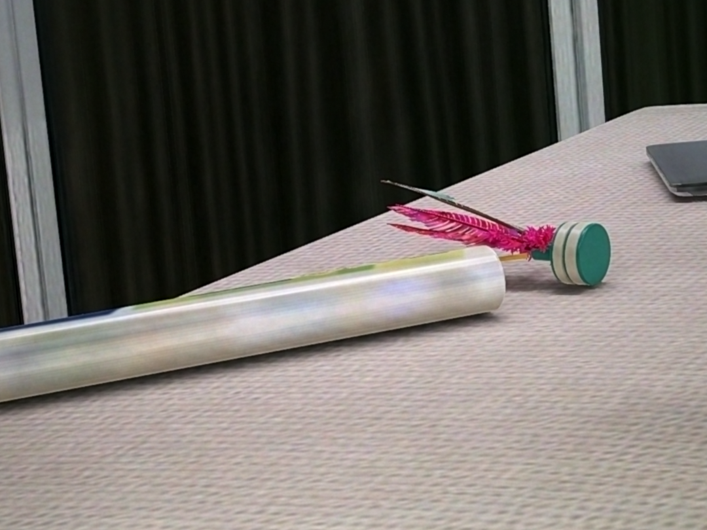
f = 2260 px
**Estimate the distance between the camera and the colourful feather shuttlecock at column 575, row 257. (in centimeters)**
roughly 133 centimeters

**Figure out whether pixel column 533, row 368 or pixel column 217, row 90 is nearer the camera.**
pixel column 533, row 368

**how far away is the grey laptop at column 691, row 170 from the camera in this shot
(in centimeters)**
roughly 166 centimeters

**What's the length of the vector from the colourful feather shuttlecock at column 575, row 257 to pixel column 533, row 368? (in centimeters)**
roughly 18 centimeters

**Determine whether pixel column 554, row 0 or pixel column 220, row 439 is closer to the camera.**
pixel column 220, row 439

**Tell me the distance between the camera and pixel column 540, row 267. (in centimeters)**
roughly 143 centimeters

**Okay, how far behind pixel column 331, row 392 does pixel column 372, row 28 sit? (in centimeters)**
roughly 104 centimeters

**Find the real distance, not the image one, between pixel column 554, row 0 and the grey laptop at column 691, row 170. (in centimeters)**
roughly 61 centimeters

